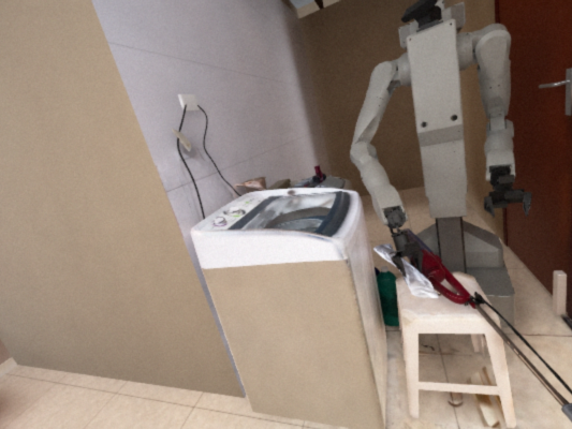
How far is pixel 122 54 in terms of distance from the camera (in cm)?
104.7

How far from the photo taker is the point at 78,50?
104.1 cm

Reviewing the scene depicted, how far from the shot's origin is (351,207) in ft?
3.995

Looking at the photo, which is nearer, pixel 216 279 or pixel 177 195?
pixel 216 279

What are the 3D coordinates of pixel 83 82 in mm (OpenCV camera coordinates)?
(-814, -530, 1084)

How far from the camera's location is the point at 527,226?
71.37 inches

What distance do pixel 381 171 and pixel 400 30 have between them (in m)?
0.760

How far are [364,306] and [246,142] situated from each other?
132.1 cm

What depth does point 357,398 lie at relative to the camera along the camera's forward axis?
43.23 inches

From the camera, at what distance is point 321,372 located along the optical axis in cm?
111.2

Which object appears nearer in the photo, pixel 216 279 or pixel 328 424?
pixel 216 279

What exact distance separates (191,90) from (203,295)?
103.0 centimetres

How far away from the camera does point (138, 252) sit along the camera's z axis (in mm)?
1333

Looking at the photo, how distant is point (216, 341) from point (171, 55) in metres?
1.414

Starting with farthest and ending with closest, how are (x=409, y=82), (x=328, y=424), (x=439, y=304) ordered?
(x=409, y=82) > (x=328, y=424) > (x=439, y=304)

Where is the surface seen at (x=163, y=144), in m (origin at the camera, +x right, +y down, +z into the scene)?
(-0.530, -0.303, 1.180)

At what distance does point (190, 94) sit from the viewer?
4.504ft
